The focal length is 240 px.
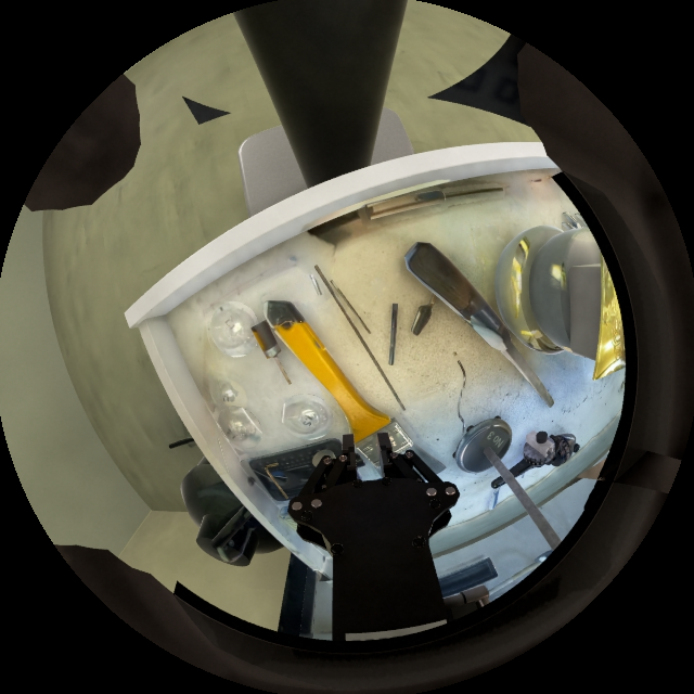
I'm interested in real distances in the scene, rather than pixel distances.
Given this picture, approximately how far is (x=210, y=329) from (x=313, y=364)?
0.101m

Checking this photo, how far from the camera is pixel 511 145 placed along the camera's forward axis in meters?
0.121

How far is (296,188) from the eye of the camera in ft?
1.690

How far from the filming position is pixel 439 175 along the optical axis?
0.476 feet

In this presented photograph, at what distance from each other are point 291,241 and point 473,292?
0.496ft

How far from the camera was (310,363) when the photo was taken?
19.6 centimetres

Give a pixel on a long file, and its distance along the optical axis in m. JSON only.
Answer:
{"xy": [451, 294], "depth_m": 0.171}

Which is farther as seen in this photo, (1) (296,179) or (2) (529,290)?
(1) (296,179)

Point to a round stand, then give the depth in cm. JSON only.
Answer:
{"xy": [485, 442], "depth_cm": 21.6}

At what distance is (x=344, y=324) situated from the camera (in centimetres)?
19.9

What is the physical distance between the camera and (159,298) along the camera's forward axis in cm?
15.4

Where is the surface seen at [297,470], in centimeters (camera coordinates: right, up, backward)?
(-5.1, -12.7, -22.7)

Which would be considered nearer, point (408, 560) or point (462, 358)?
point (408, 560)

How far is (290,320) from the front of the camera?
188 mm

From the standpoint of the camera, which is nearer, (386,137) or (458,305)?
(458,305)

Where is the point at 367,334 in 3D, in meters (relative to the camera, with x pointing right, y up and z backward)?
(0.017, 0.010, -0.201)

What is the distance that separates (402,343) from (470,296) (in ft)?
0.225

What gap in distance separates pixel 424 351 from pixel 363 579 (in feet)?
0.576

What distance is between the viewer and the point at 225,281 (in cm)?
18.9
